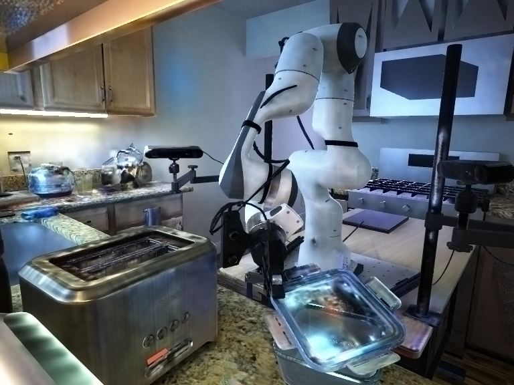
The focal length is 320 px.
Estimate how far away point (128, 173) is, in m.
2.021
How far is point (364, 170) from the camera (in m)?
0.850
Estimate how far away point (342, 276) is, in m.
0.593
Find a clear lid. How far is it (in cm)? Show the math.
Location: (358, 329)
Edge pixels: (274, 307), (404, 337)
Span in pixels = √((404 - 274)² + (337 - 307)²) = 133 px
Physical span ≈ 19.7 cm
Depth = focal length · physical span / span in pixels = 320 · 19.7 / 133 = 47.4 cm
